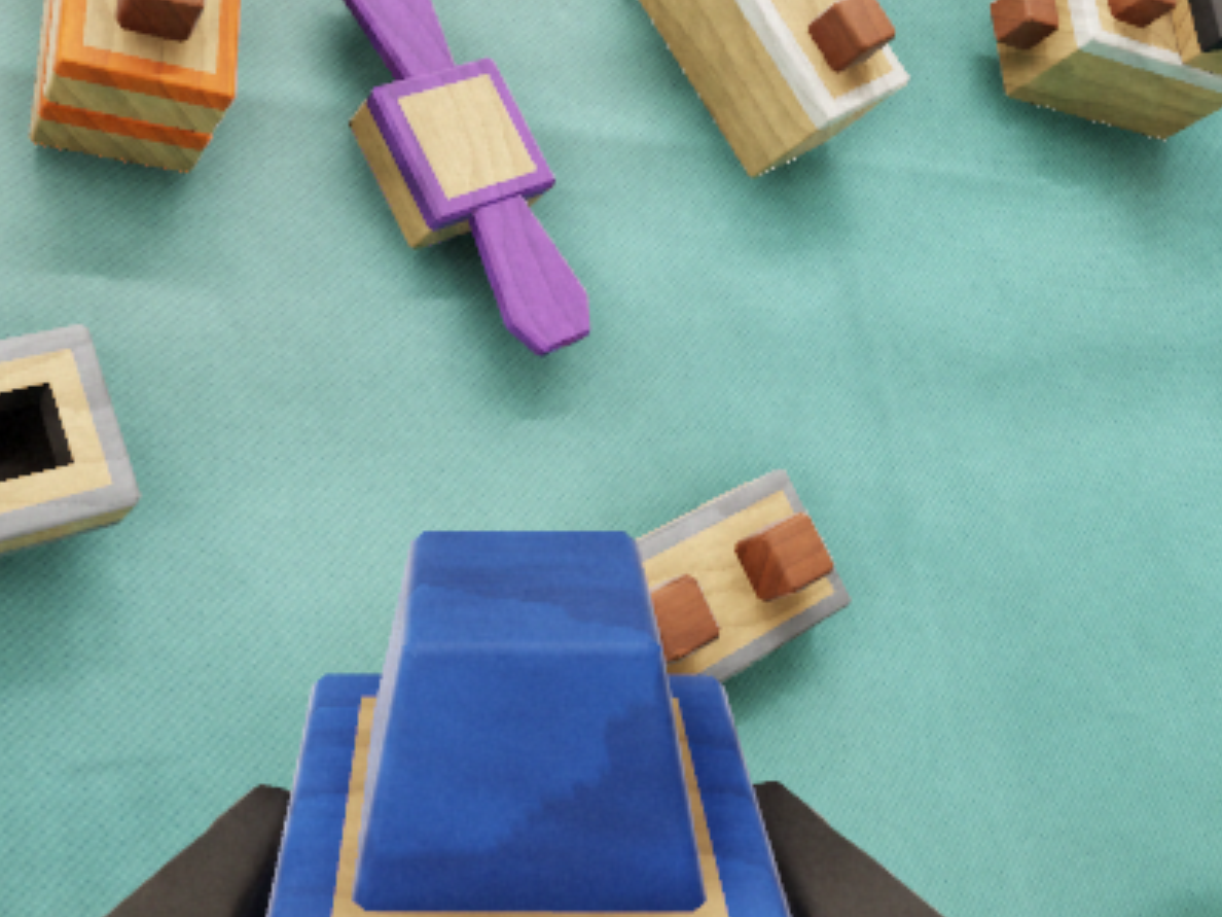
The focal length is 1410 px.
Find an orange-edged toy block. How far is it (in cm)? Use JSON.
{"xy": [118, 84], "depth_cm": 24.7}
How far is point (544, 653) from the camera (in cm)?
8.1
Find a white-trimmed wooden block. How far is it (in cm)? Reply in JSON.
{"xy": [1112, 16], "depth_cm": 37.8}
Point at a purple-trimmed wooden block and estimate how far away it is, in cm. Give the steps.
Pixel: (452, 137)
Endpoints: (379, 185), (521, 115)
Apparent span = sqrt((521 - 379)**2 + (185 - 115)**2) = 158 px
Real span ~ 3.4 cm
Distance = focal length * real span / apparent span = 1410 * 3.4 / 158 = 30.3 cm
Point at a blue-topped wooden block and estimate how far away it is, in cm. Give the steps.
Pixel: (597, 878)
Endpoints: (281, 851), (771, 854)
Apparent span = sqrt((771 - 281)**2 + (854 - 851)**2) = 490 px
Real span ~ 3.1 cm
Distance = focal length * real span / apparent span = 1410 * 3.1 / 490 = 8.9 cm
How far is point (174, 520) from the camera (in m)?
0.254
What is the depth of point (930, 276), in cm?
36.0
